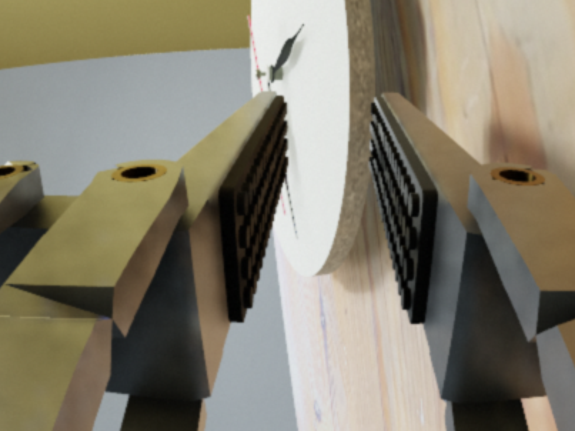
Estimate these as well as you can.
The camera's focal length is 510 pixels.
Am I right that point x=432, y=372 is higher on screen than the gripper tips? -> no
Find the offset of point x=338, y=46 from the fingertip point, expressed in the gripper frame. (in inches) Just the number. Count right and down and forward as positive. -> 0.1, -0.8, 1.7
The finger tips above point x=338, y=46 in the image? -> no
